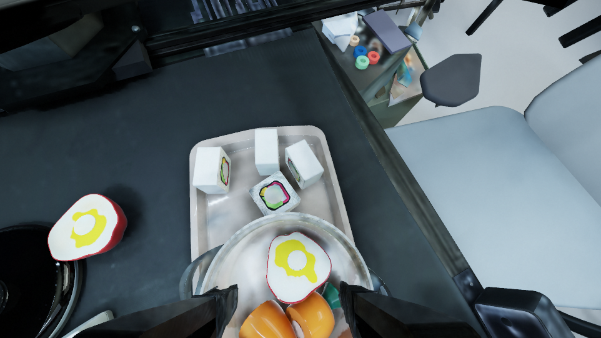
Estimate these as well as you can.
How far must you still advance to be level with the white block at x=285, y=200? Answer in a sentence.
The gripper's remaining advance to be level with the white block at x=285, y=200 is 59 mm.

State the distance between the gripper fingertips and the toy food at x=96, y=230. Answer in a sentence.
The distance from the fingertips to the toy food at x=96, y=230 is 172 mm.

How far forward along the gripper's pointing direction does point x=5, y=70 sit relative to the gripper's fingertips? Answer in a sentence.
The approach-axis offset between the TCP and point x=5, y=70 is 75 mm.

Break down the path from the hand to point x=86, y=120 into its three gripper-frame parts. Answer in a sentence.
Using the gripper's own axes, the move from the fingertips to point x=86, y=120 is 238 mm left, 136 mm up and 99 mm forward.

Say whether the arm needs to shift left or right to align with point x=128, y=89. Answer in a sentence.
Relative to the end effector, point x=128, y=89 falls on the left.

lateral delta fingertips to point x=5, y=70
Answer in a sentence.
The sideways correction needed to align the end effector with point x=5, y=70 is 292 mm left.

The gripper should point straight at the white block at x=285, y=200. How far must it move in each in-plane direction? Answer in a sentence.
The end effector points straight at the white block at x=285, y=200 after shifting 7 mm left and 50 mm up.

Along the approach direction, how far must the gripper still advance to reach point x=128, y=89? Answer in a sentence.
In the gripper's forward direction, the gap from the tips to point x=128, y=89 measures 116 mm.

